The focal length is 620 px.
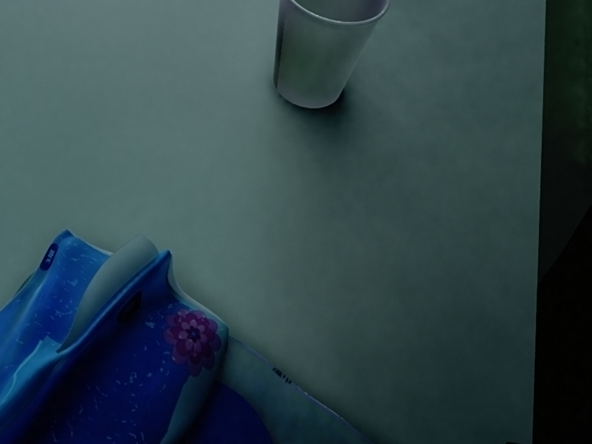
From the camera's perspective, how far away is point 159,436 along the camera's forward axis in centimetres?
27.4

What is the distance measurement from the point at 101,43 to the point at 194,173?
13.1 cm

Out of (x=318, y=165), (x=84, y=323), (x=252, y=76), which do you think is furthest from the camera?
(x=252, y=76)

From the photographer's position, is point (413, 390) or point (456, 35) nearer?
point (413, 390)

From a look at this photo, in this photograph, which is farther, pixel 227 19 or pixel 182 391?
pixel 227 19

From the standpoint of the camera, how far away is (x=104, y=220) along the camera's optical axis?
370 mm

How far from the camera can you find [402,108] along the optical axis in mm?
471

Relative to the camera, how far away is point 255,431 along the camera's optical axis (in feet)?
0.994

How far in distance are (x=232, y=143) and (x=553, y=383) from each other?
32.9 cm

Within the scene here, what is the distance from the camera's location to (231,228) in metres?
0.384

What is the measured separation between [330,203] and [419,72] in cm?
15.9

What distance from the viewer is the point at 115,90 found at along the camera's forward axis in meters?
0.425

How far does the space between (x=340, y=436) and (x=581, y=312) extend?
10.39 inches

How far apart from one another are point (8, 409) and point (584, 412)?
0.396m

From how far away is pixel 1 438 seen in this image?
0.229m

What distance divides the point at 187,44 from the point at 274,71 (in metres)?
0.071

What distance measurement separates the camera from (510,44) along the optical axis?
0.541 meters

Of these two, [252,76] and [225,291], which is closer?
[225,291]

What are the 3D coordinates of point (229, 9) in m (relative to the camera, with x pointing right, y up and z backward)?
(-0.053, 0.169, -0.494)

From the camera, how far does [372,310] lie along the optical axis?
37.2 centimetres

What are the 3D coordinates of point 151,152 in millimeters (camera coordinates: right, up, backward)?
(-94, 45, -403)

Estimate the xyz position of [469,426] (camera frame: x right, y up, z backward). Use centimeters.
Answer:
(9.6, -11.2, -34.5)

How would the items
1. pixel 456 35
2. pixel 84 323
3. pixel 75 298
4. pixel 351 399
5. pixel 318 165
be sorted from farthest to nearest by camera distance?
pixel 456 35 → pixel 318 165 → pixel 351 399 → pixel 75 298 → pixel 84 323
